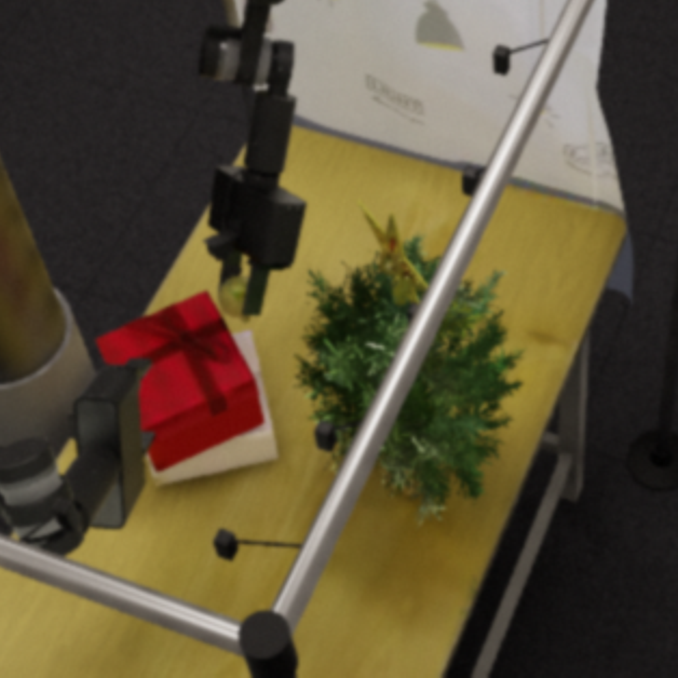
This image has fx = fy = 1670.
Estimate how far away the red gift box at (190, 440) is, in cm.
204.6
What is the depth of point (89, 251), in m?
3.309
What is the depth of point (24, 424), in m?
2.211
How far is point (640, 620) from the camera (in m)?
2.787
